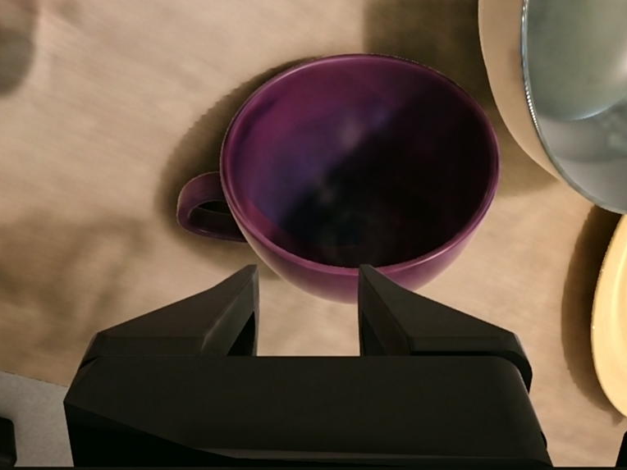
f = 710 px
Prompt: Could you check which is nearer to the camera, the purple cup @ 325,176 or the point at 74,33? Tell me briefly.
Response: The nearer one is the point at 74,33.

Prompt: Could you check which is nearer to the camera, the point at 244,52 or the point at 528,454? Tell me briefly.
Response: The nearer one is the point at 528,454.

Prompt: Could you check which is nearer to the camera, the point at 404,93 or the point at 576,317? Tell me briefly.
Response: The nearer one is the point at 404,93.

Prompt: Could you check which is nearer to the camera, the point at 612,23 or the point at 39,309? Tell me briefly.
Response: The nearer one is the point at 39,309.

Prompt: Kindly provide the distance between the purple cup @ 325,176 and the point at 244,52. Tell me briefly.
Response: roughly 2.5 in

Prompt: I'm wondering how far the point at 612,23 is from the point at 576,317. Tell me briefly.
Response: Close to 6.6 in.

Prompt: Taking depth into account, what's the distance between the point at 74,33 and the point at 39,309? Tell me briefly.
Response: It comes to 4.3 in.

